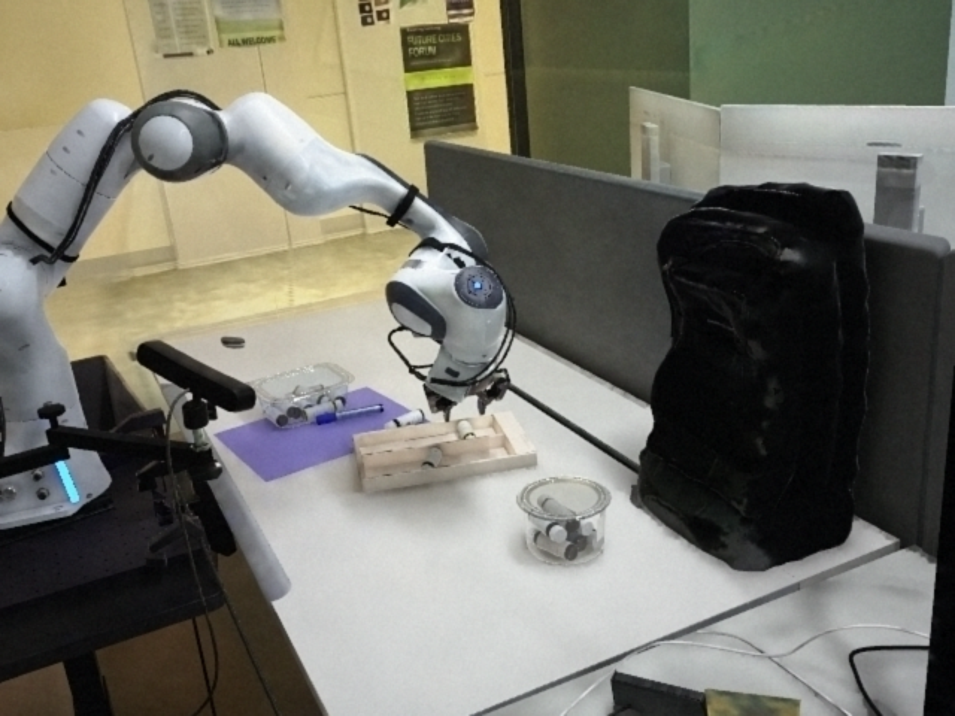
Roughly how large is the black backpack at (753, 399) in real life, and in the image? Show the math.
True size ≈ 50.2 cm
Edge pixels: (736, 569), (777, 182)
Size in the image = sqrt((777 - 736)^2 + (569 - 182)^2) = 389 px
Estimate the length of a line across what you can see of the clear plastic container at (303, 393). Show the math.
True size ≈ 17.7 cm
Edge pixels: (261, 407), (352, 382)
Size in the image = sqrt((352 - 261)^2 + (407 - 382)^2) = 94 px
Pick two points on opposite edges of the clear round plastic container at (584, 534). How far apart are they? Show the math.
True size ≈ 10.8 cm
Edge pixels: (526, 542), (604, 525)
Size in the image = sqrt((604 - 526)^2 + (542 - 525)^2) = 80 px
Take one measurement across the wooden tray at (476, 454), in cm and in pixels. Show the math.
True size ≈ 28.8 cm
Edge pixels: (356, 463), (527, 437)
Size in the image = sqrt((527 - 356)^2 + (463 - 437)^2) = 173 px
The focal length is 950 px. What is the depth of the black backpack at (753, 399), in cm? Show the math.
Depth = focal length * true size / size in the image = 950 * 50.2 / 389 = 122.6 cm
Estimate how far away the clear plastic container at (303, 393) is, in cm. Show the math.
Depth = focal length * true size / size in the image = 950 * 17.7 / 94 = 178.9 cm
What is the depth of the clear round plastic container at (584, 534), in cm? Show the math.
Depth = focal length * true size / size in the image = 950 * 10.8 / 80 = 128.2 cm
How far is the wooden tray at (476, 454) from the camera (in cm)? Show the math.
Depth = focal length * true size / size in the image = 950 * 28.8 / 173 = 158.2 cm
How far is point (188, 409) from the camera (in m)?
1.110
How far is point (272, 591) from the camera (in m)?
1.291
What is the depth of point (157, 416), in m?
1.716
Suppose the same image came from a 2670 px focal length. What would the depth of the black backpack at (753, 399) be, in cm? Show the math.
Depth = focal length * true size / size in the image = 2670 * 50.2 / 389 = 344.6 cm
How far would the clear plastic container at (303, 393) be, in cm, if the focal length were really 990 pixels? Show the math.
Depth = focal length * true size / size in the image = 990 * 17.7 / 94 = 186.4 cm
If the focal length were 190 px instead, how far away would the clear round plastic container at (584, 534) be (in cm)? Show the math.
Depth = focal length * true size / size in the image = 190 * 10.8 / 80 = 25.6 cm
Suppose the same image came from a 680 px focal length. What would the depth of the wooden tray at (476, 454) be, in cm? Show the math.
Depth = focal length * true size / size in the image = 680 * 28.8 / 173 = 113.2 cm
